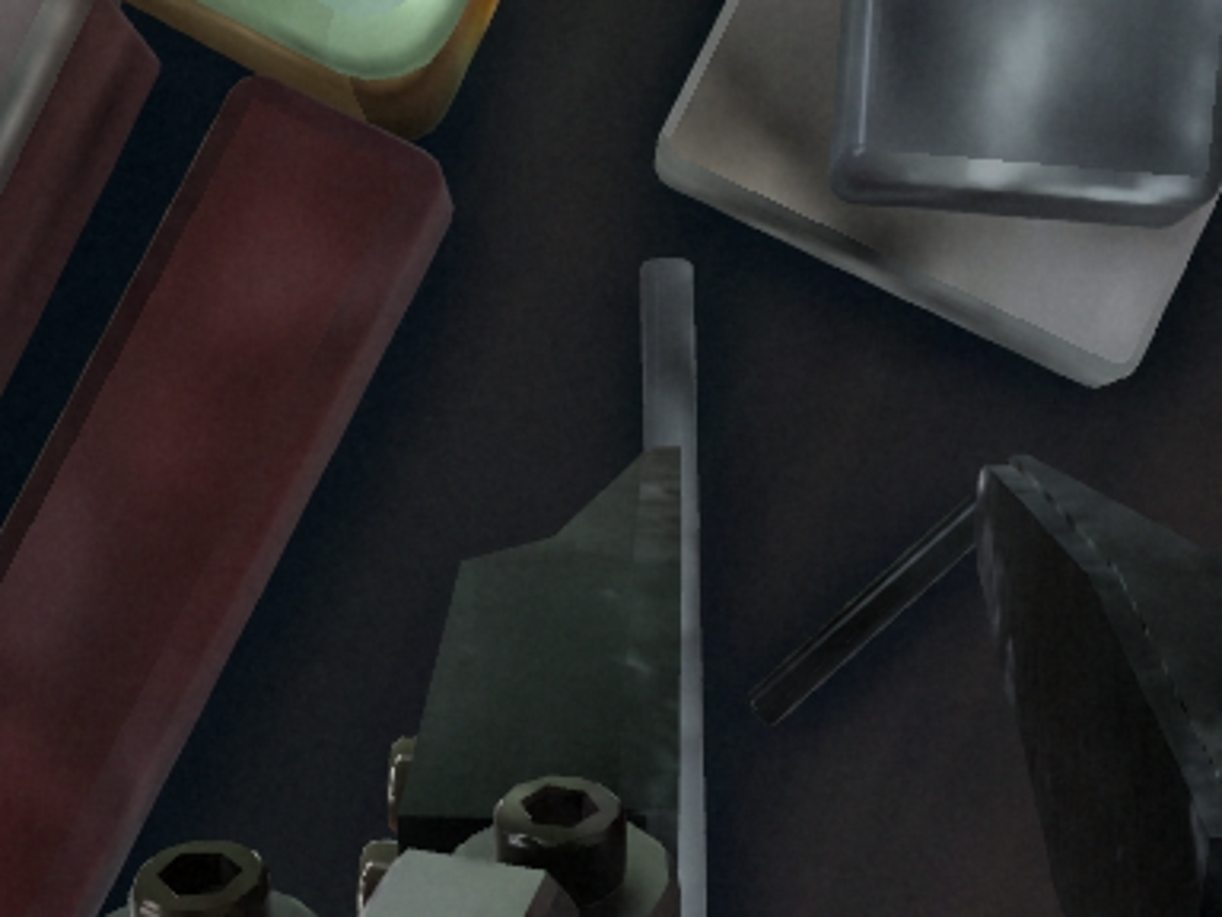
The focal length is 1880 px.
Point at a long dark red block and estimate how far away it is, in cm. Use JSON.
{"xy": [265, 380], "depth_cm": 21.7}
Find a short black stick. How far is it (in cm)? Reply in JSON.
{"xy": [828, 651], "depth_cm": 23.2}
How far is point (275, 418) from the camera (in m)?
0.216
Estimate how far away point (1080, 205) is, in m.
0.216
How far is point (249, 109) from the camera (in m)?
0.220
